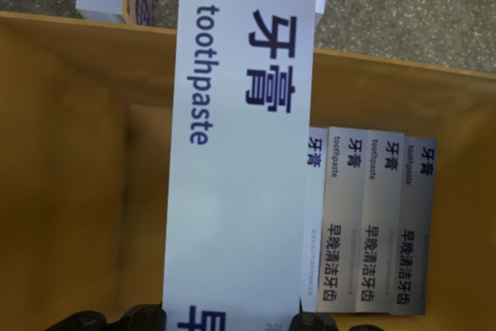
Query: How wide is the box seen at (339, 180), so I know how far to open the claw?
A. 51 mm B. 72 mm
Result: A
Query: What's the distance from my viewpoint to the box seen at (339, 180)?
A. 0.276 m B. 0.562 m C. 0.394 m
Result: C
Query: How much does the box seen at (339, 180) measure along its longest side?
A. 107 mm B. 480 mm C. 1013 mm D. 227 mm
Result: D
